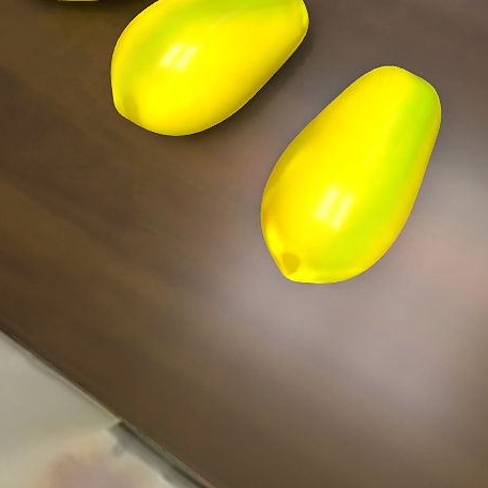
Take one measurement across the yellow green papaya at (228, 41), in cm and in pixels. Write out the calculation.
Actual size ≈ 10.7 cm
Endpoints: (113, 99), (303, 4)
Apparent size = sqrt((303 - 113)^2 + (99 - 4)^2) = 212 px
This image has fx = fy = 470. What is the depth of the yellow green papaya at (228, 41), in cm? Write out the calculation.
Depth = focal length * actual size / apparent size = 470 * 10.7 / 212 = 23.7 cm
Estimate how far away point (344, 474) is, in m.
0.264
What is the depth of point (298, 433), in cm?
27.0
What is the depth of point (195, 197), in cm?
28.4
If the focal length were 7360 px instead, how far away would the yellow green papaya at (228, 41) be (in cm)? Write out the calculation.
Depth = focal length * actual size / apparent size = 7360 * 10.7 / 212 = 371.5 cm
